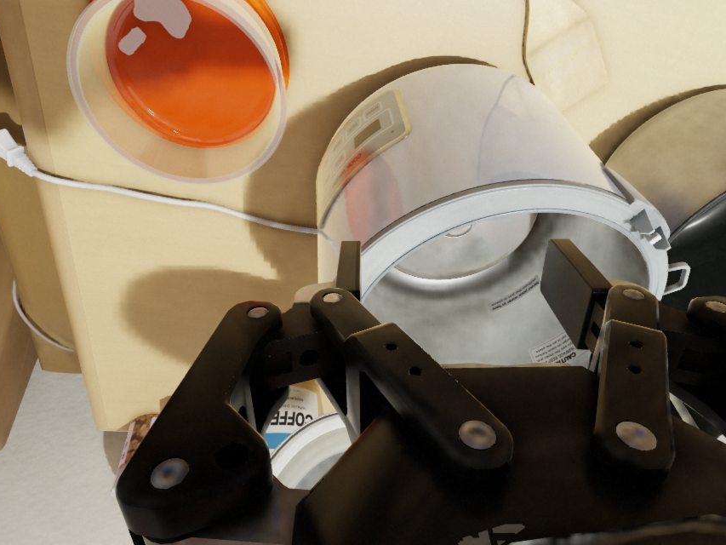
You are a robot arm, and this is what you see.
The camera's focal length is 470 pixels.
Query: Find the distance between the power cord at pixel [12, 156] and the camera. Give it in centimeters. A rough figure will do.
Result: Somewhere near 44cm.
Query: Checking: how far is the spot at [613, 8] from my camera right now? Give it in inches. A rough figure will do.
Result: Depth: 16in.
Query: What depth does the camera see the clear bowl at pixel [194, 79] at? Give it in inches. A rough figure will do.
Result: 16in.
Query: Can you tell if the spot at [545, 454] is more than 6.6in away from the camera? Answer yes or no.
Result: No
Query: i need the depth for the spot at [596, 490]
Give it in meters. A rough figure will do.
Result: The camera is 0.07m from the spot at [596, 490].
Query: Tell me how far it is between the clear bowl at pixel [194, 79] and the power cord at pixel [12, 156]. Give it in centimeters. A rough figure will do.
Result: ~20cm
